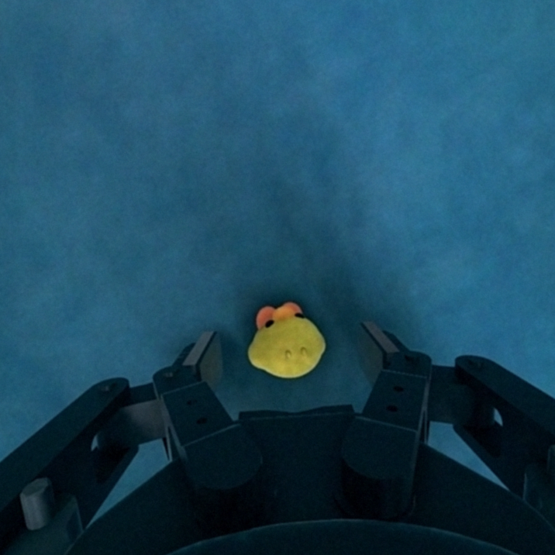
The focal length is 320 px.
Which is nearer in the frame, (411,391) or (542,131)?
(411,391)

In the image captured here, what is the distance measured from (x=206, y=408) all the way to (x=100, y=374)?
0.12 meters

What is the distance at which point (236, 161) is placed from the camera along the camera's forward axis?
15.1 cm

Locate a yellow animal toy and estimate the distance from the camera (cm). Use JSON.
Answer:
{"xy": [280, 329], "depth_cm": 14.3}

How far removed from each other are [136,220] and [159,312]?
4.8cm

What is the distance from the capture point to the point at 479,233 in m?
0.16

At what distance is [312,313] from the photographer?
0.17 metres

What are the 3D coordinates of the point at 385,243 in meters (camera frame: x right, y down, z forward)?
(0.054, -0.017, 0.159)

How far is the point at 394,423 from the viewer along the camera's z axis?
6.9 cm

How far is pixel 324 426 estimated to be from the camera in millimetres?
78

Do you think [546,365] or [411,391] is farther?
[546,365]

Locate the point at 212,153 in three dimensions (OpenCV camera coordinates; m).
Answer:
(-0.031, -0.059, 0.150)

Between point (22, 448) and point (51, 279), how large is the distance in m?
0.11

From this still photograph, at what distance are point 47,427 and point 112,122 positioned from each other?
129 mm

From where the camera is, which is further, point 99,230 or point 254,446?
point 99,230

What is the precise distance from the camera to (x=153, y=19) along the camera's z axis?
13.9 cm

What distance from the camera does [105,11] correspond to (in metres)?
0.14

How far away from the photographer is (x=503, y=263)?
0.16 metres
